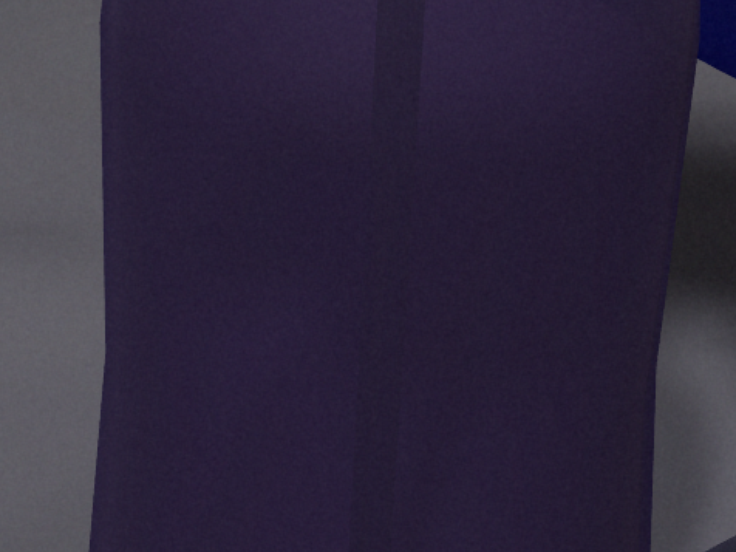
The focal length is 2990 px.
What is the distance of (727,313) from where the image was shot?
1.174 ft

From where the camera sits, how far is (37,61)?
0.397 meters

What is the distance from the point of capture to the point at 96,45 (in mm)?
400

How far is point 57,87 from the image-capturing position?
39.3cm

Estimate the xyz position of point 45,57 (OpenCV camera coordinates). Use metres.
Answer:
(-0.043, -0.029, 0.397)

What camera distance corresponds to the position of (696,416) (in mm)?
343

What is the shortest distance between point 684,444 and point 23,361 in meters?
0.077

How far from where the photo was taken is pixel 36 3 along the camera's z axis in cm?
40.6

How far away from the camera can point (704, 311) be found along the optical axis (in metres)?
0.358

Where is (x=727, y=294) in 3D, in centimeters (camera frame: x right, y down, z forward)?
(4.3, 0.2, 36.1)

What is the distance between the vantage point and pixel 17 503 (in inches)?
13.02

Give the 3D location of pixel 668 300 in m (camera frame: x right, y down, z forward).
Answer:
(0.036, 0.003, 0.360)

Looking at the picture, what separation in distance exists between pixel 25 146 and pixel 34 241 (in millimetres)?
21

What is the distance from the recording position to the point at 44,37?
0.401 metres
